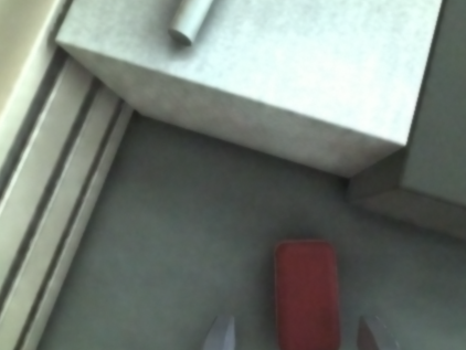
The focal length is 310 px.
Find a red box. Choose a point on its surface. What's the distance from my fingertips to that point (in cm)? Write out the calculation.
Where the fingertips would meet: at (296, 329), depth ≈ 12.1 cm
Red box: at (310, 272), depth ≈ 12.7 cm
Ahead = object depth - fingertip depth = 12.7 - 12.1 = 0.6 cm
Right of the fingertips ≈ 0.7 cm
Down from the fingertips ≈ -2.1 cm
Total distance = √(ahead² + right² + down²) = √(0.6² + 0.7² + (-2.1)²) = 2.3 cm
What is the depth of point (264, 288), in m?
0.155
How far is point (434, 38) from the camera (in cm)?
10.2
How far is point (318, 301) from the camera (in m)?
0.125
